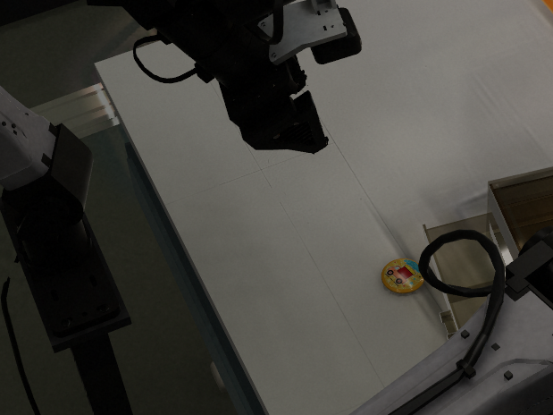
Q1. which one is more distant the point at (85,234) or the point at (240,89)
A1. point at (85,234)

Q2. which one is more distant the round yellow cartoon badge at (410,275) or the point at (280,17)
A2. round yellow cartoon badge at (410,275)

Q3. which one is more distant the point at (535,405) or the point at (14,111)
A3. point at (14,111)

